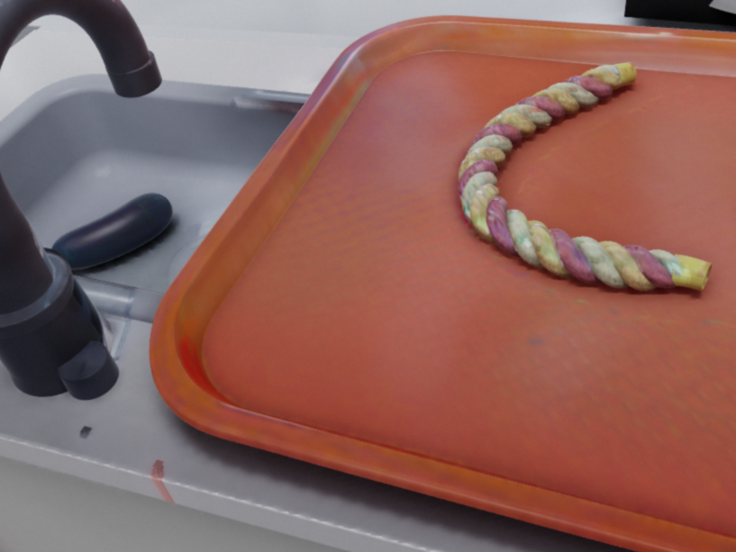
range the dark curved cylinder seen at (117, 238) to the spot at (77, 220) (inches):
2.6
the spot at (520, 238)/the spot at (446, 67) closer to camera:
spot at (520, 238)
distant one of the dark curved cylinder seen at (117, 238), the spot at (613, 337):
dark curved cylinder seen at (117, 238)
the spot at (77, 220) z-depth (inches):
19.0
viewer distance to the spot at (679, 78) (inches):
15.8
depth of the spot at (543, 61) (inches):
16.9
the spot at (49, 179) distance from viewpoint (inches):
19.0
